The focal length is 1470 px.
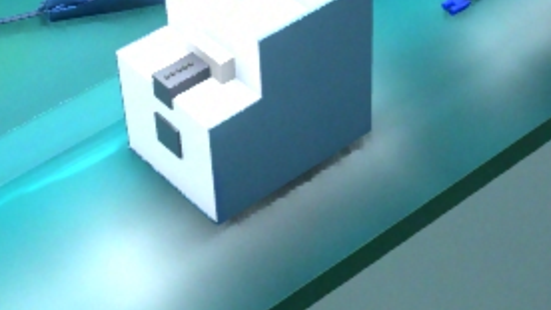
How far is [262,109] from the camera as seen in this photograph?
118.6 centimetres

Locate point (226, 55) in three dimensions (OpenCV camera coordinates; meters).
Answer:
(-0.039, -0.080, 1.184)

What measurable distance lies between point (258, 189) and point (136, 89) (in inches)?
5.19

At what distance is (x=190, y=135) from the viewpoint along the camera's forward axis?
1.19m

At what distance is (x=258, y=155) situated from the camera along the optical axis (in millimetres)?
1216

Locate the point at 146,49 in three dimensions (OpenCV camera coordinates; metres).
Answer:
(-0.107, -0.088, 1.229)

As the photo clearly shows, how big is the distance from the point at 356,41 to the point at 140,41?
0.18 m

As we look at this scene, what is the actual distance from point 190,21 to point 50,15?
0.857 feet

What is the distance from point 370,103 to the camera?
1.28 m

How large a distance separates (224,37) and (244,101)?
54mm

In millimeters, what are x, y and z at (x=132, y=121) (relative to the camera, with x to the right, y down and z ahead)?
(-123, -29, 1269)

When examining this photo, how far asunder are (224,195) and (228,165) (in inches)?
1.22

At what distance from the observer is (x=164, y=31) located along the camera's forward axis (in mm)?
1245

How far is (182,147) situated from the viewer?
3.976 ft

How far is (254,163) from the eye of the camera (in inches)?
47.96

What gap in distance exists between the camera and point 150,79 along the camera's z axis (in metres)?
1.20

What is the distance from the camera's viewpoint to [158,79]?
3.878 ft
